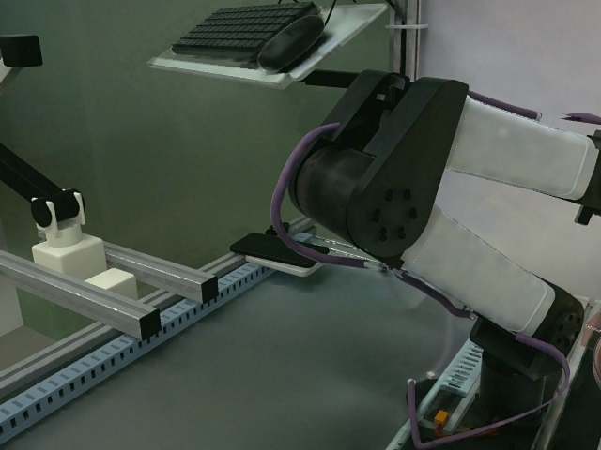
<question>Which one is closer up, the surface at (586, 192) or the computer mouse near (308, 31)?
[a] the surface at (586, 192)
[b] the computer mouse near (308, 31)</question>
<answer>[a]</answer>
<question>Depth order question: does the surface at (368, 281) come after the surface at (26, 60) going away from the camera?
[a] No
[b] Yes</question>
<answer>[b]</answer>
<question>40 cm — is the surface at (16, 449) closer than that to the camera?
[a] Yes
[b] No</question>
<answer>[b]</answer>
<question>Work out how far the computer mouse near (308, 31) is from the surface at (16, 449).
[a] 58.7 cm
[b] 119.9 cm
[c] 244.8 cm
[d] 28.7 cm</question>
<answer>[a]</answer>
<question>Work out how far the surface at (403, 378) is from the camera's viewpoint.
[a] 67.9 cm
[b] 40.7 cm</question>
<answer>[a]</answer>
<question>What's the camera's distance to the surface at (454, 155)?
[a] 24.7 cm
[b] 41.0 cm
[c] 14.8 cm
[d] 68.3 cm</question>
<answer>[b]</answer>
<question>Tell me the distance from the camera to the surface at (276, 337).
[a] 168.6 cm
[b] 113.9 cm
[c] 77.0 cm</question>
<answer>[c]</answer>
